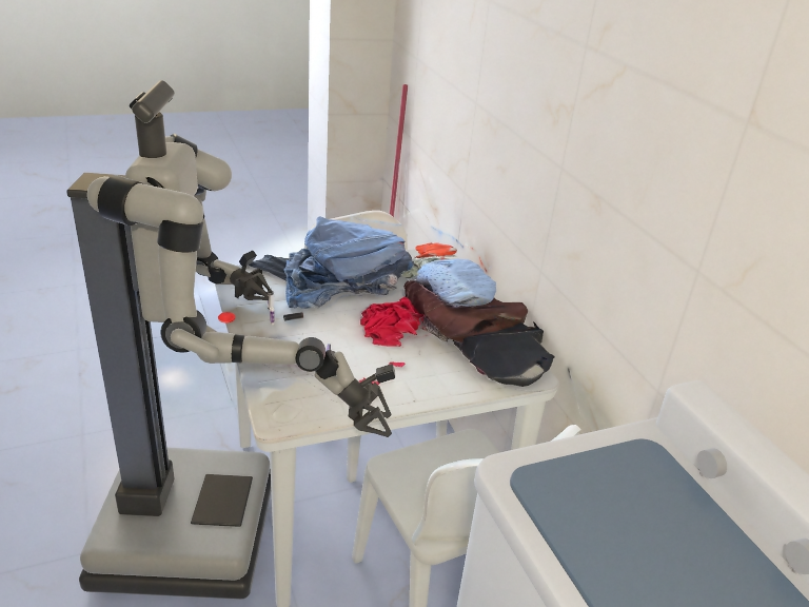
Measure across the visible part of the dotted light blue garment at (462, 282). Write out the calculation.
True span ≈ 23.8 cm
Endpoints: (417, 282), (496, 282)
Span in the image = 496 − 417 = 79 px
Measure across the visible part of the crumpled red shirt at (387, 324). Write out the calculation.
True span ≈ 17.5 cm
Endpoints: (364, 329), (420, 318)
Span in the image = √((420 − 364)² + (329 − 318)²) = 57 px
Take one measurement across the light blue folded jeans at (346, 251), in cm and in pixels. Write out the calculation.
True span ≈ 30.1 cm
Endpoints: (304, 244), (397, 260)
Span in the image = √((397 − 304)² + (260 − 244)²) = 94 px
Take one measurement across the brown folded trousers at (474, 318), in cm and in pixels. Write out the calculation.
True span ≈ 31.4 cm
Endpoints: (409, 305), (511, 326)
Span in the image = √((511 − 409)² + (326 − 305)²) = 104 px
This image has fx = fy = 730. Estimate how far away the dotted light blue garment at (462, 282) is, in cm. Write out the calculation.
Depth = focal length × true span / span in the image = 730 × 23.8 / 79 = 219.9 cm
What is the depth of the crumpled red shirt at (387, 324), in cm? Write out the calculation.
Depth = focal length × true span / span in the image = 730 × 17.5 / 57 = 224.1 cm
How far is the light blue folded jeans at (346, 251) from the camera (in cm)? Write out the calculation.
Depth = focal length × true span / span in the image = 730 × 30.1 / 94 = 233.8 cm
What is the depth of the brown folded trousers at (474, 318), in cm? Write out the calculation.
Depth = focal length × true span / span in the image = 730 × 31.4 / 104 = 220.4 cm
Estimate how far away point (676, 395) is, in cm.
132.2
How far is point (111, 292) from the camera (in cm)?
179.0
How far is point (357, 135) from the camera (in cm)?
321.6
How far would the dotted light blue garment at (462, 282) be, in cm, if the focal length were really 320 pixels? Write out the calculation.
Depth = focal length × true span / span in the image = 320 × 23.8 / 79 = 96.4 cm
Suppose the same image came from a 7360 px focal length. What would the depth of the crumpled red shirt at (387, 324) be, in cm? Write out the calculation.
Depth = focal length × true span / span in the image = 7360 × 17.5 / 57 = 2259.6 cm
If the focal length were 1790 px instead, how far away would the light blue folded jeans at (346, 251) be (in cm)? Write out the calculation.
Depth = focal length × true span / span in the image = 1790 × 30.1 / 94 = 573.2 cm
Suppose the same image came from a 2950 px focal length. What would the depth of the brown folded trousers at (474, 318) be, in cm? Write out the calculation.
Depth = focal length × true span / span in the image = 2950 × 31.4 / 104 = 890.7 cm
